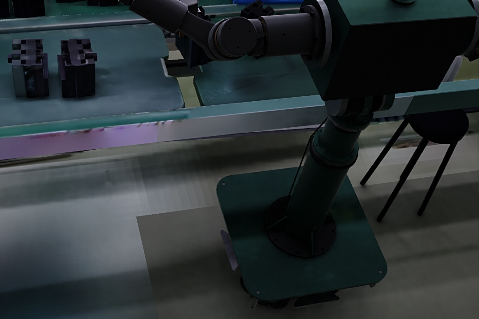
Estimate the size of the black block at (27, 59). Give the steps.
Actual size ≈ 16.5 cm
Opposite edges: (26, 38), (30, 97)
Size in the image = sqrt((30 - 26)^2 + (97 - 38)^2) = 59 px
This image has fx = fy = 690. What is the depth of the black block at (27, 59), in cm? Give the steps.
Depth = focal length * actual size / size in the image = 690 * 16.5 / 59 = 193.0 cm
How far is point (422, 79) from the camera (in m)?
1.726
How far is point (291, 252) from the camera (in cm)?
230.4
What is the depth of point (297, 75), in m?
2.160
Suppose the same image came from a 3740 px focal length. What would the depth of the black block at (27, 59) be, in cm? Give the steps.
Depth = focal length * actual size / size in the image = 3740 * 16.5 / 59 = 1045.9 cm
